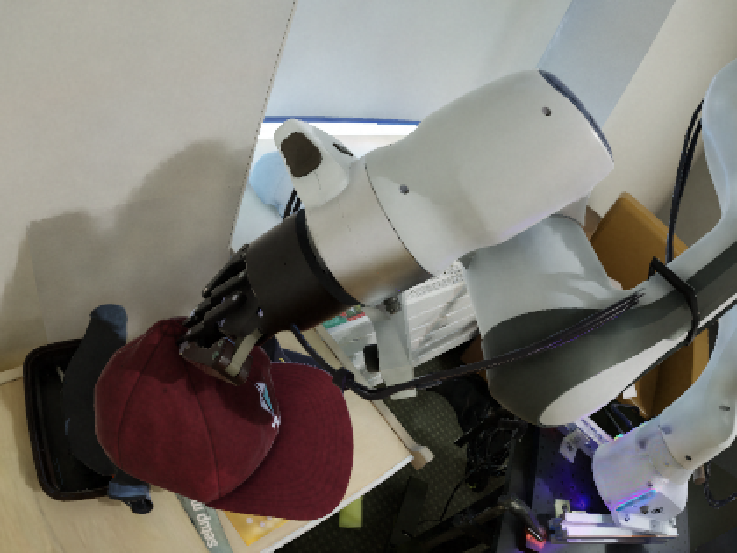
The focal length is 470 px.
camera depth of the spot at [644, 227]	1.67 m
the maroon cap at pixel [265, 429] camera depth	0.40 m
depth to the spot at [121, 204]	0.56 m
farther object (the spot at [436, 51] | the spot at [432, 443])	The spot at [432, 443]
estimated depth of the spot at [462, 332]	1.65 m
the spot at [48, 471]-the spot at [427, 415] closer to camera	The spot at [48, 471]
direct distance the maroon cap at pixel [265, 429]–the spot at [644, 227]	1.79 m
